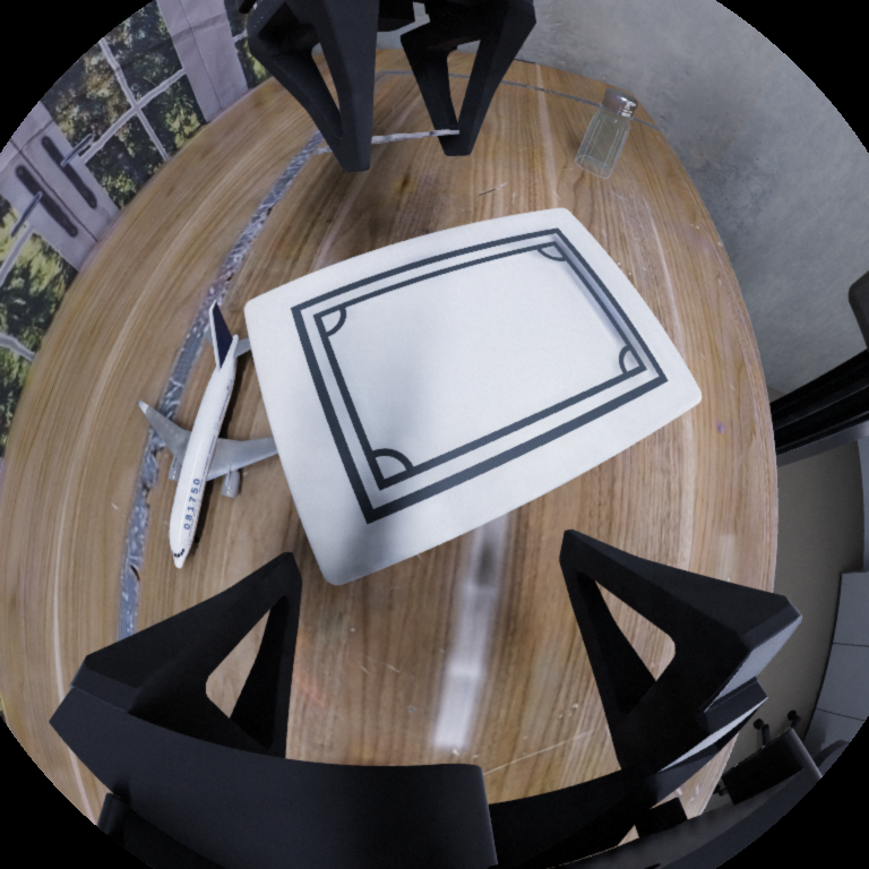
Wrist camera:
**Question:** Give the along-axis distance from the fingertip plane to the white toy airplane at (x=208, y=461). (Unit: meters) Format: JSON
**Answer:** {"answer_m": 0.074}

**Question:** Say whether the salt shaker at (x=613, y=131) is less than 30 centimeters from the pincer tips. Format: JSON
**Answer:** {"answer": false}

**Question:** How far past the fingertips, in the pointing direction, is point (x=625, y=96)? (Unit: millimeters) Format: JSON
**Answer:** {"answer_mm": 196}

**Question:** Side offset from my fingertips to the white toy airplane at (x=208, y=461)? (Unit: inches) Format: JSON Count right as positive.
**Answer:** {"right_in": -4.7}

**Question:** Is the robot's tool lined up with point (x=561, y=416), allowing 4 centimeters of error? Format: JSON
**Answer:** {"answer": false}

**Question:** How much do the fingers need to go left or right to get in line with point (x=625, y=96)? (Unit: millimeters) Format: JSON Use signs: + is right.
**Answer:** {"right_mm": 193}

